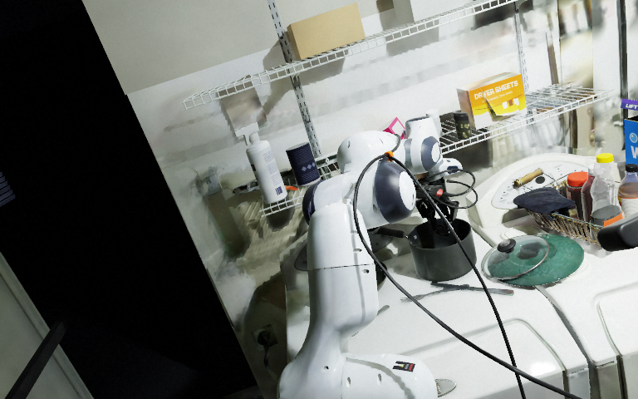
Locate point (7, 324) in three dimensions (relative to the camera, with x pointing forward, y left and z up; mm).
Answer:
(1622, 1186, -476)

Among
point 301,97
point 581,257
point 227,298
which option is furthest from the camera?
point 227,298

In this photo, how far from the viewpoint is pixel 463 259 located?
1.21m

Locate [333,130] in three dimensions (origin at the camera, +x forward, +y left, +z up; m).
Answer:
(1.641, -0.056, 0.267)

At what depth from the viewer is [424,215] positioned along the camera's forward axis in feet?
4.24

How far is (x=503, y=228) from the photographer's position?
140.4 cm

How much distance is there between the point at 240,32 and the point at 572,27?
49.52 inches

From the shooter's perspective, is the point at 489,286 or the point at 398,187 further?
the point at 489,286

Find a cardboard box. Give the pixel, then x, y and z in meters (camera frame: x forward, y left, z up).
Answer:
(345, 31), at (1.346, -0.085, 0.532)

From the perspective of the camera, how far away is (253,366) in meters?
1.94

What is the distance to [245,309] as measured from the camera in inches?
72.34

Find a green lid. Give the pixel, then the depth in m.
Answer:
[558,261], 1.109 m

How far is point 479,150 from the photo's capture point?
1752 mm

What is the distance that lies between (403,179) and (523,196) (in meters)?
0.79

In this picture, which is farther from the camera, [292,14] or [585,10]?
[585,10]

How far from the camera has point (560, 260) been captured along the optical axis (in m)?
1.11

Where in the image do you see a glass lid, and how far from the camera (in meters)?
(527, 252), 1.152 meters

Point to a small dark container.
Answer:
(466, 131)

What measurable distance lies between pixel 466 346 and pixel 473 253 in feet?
0.98

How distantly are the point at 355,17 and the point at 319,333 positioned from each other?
3.419ft

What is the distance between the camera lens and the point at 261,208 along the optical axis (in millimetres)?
1701
